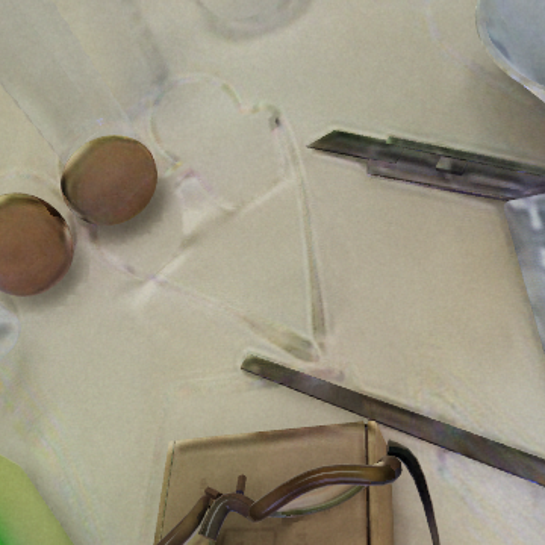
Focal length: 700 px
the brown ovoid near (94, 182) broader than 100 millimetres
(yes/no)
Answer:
no
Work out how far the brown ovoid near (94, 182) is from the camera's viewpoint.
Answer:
approx. 415 millimetres
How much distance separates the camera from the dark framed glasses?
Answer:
approx. 235 millimetres
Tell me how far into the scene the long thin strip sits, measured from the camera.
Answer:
approx. 302 millimetres
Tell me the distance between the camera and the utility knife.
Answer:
approx. 388 millimetres
